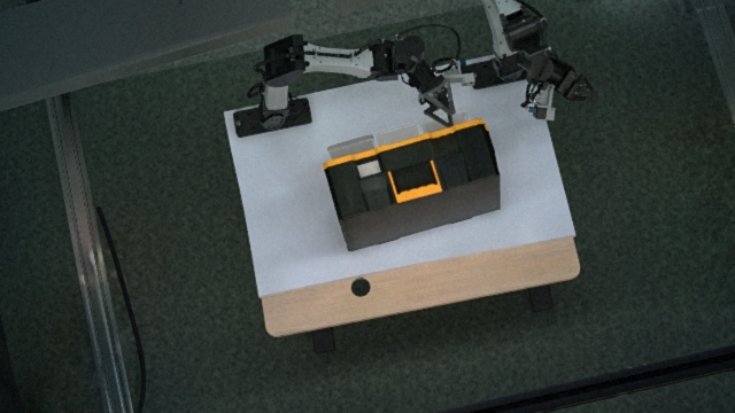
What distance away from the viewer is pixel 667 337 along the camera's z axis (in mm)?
5134

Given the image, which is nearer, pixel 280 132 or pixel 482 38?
pixel 280 132

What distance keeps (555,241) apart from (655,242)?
2.112 feet

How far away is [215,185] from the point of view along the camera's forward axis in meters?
5.351

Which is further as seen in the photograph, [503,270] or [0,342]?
[0,342]

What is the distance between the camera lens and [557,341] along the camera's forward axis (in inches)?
202.88

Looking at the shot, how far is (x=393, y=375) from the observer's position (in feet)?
16.926

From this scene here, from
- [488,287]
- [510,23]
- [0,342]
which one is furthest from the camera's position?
[0,342]

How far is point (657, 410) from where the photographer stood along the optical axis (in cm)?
508.0

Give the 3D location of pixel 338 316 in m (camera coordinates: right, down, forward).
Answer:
(-0.074, 0.275, 4.649)

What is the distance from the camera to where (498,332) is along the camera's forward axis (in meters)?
5.172

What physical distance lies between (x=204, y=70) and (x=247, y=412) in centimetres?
102.8

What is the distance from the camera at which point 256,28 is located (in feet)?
8.363

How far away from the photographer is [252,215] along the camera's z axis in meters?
4.716

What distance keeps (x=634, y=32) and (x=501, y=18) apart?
116.7 centimetres

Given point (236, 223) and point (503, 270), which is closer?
point (503, 270)

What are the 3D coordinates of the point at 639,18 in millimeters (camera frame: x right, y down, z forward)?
(792, -548, 5401)

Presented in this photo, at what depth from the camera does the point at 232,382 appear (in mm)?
5186

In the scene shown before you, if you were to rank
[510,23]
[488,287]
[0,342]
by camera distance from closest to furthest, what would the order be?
[510,23]
[488,287]
[0,342]

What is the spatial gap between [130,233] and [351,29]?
2.901 ft

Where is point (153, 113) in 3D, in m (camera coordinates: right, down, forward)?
(-0.628, -0.274, 5.427)

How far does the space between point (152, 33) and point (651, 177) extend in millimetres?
2939

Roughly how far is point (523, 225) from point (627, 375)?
1535 millimetres
